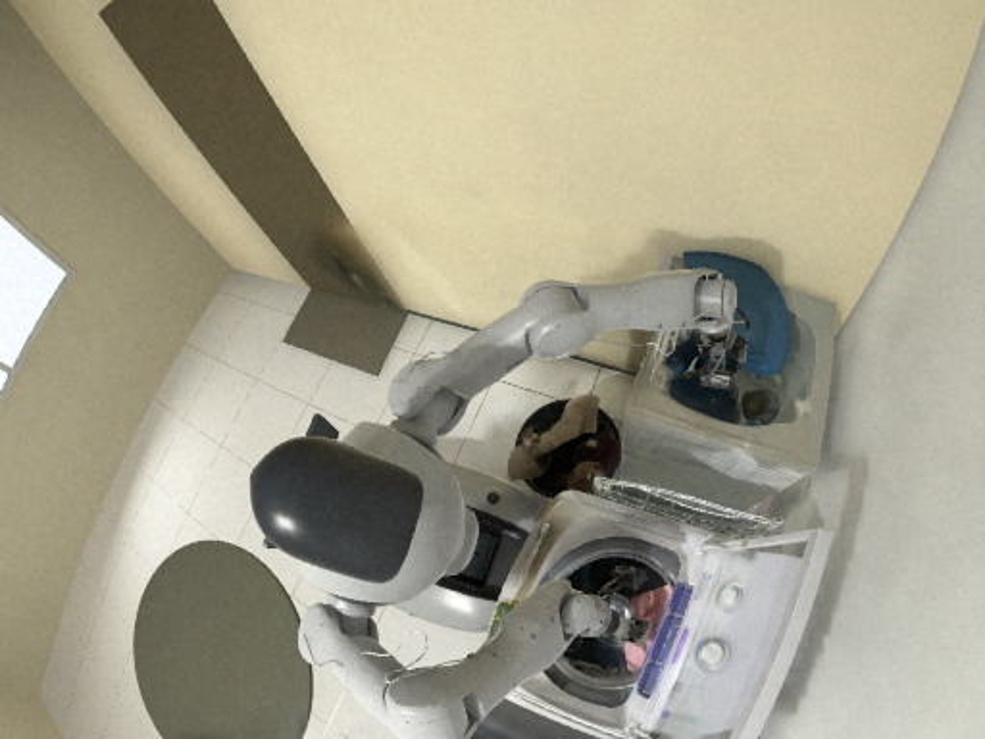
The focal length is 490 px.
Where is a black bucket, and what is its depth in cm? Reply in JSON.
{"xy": [537, 418], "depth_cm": 177.1}
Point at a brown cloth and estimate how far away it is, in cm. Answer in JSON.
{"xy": [535, 466], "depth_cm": 163.7}
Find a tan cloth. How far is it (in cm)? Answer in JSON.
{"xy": [564, 430], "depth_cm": 164.8}
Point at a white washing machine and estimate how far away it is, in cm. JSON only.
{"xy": [733, 636], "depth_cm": 72.3}
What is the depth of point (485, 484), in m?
1.764
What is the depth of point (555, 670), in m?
1.057
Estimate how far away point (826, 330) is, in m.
1.161
